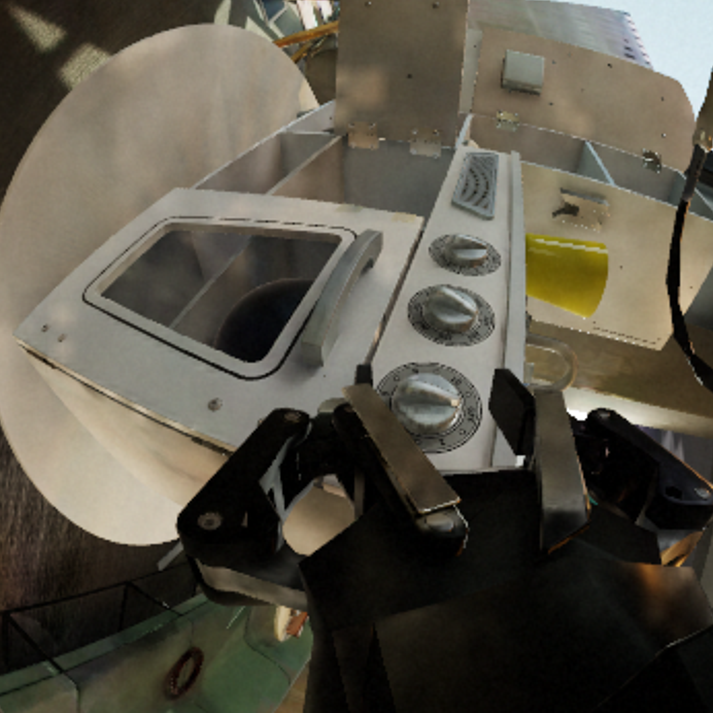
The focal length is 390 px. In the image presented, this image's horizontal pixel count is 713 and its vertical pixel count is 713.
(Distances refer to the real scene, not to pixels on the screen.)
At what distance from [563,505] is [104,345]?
277mm

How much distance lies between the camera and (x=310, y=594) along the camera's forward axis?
6.5cm

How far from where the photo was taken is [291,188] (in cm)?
43.1

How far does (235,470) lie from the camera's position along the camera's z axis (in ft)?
0.302

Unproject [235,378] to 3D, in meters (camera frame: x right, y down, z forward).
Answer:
(-0.069, 0.013, 0.218)

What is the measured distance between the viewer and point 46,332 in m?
0.244

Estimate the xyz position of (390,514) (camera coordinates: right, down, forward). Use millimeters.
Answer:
(7, 36, 84)

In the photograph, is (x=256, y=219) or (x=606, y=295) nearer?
(x=256, y=219)

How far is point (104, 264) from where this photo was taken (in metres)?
0.299

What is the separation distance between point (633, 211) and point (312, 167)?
47.1 centimetres

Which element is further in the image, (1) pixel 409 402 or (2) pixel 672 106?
(2) pixel 672 106

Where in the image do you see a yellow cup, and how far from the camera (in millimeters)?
[553,260], 310 millimeters

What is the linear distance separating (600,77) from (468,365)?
81.2cm

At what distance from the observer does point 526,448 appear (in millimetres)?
131

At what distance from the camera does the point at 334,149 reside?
1.688 feet

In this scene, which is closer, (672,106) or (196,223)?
(196,223)

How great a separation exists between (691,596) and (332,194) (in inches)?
23.69

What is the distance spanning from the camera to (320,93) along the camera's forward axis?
1.501 meters
